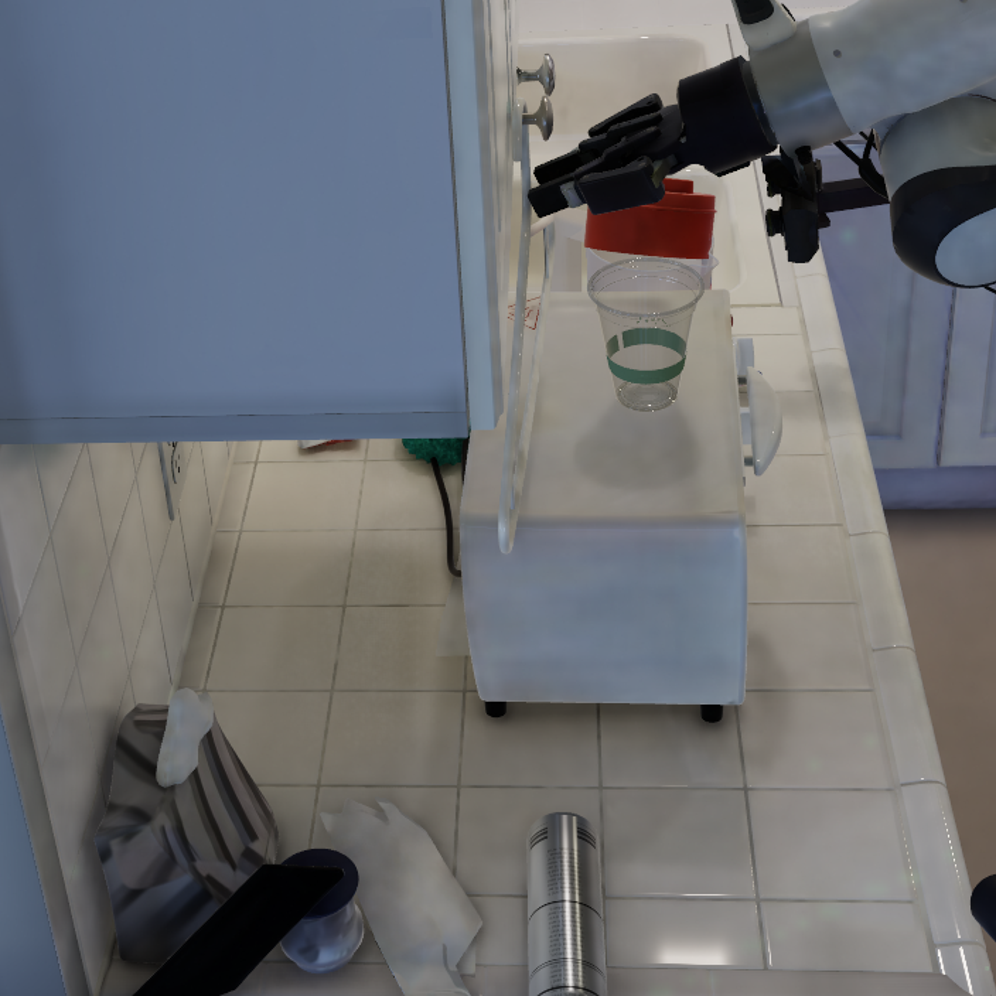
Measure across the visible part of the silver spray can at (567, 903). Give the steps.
Actual size ≈ 5.3 cm
Endpoints: (528, 905), (602, 903)
Size in pixels = √((602 - 528)² + (905 - 903)²) = 74 px
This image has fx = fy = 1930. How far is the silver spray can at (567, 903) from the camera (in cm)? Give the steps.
Depth = focal length · actual size / size in pixels = 1930 · 5.3 / 74 = 138.2 cm
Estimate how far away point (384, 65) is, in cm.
98.7
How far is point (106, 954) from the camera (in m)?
1.395
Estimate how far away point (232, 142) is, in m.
1.017
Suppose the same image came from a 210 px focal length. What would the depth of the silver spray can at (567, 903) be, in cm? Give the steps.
Depth = focal length · actual size / size in pixels = 210 · 5.3 / 74 = 15.0 cm
